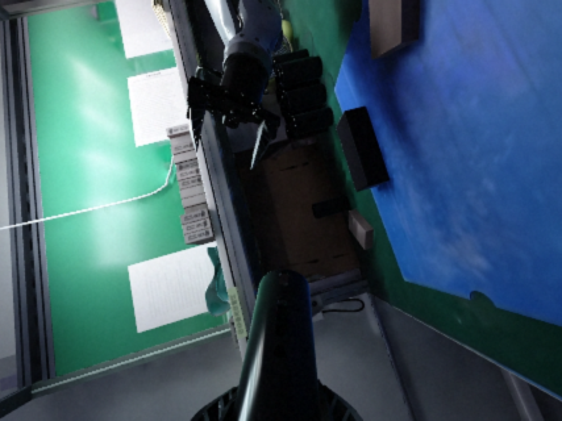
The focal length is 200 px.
> The black case at (x=358, y=126) — depth? Answer in a sentence.
The depth of the black case at (x=358, y=126) is 380mm.
> how far away is pixel (x=352, y=149) from the camera in this shot
Answer in a sentence.
From the lens, pixel (x=352, y=149) is about 393mm away.
> Pixel (x=203, y=24) or pixel (x=465, y=179): which one is nearer the camera? Answer in a sentence.
The nearer to the camera, of pixel (x=203, y=24) and pixel (x=465, y=179), is pixel (x=465, y=179).
> Estimate depth: pixel (x=95, y=308). Answer in a sentence.
The z-distance from the camera to pixel (x=95, y=308) is 684mm.
